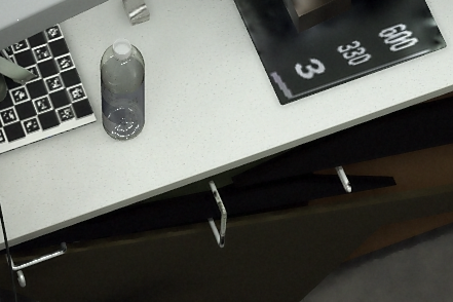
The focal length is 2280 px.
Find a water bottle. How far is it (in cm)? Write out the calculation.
Position in the image: (126, 104)
Endpoints: (100, 92), (144, 92)
Apparent span = 144 - 100 = 44 px
True span ≈ 7.1 cm
Depth = focal length · true span / apparent span = 2280 · 7.1 / 44 = 367.9 cm
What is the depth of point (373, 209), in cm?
436.4
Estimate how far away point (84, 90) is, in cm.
390.3
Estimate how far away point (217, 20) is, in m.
3.991
